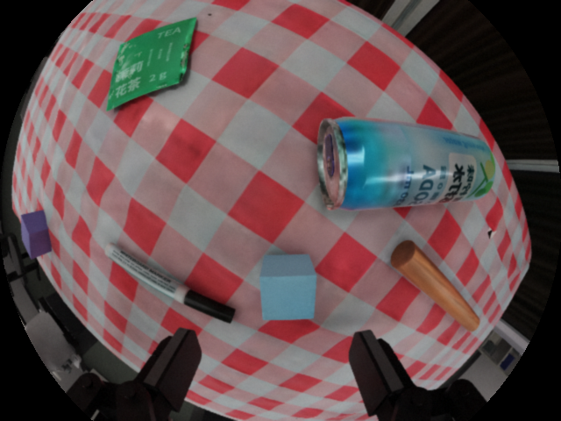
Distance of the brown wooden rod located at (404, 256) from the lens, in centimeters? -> 13.2 cm
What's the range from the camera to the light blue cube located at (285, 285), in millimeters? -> 113 mm
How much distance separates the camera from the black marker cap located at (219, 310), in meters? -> 0.142 m
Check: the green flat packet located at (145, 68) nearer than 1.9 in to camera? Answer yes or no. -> No
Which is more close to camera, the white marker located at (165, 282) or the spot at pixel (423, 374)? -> The white marker located at (165, 282)
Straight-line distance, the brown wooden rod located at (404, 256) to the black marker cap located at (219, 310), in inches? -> 6.2 in
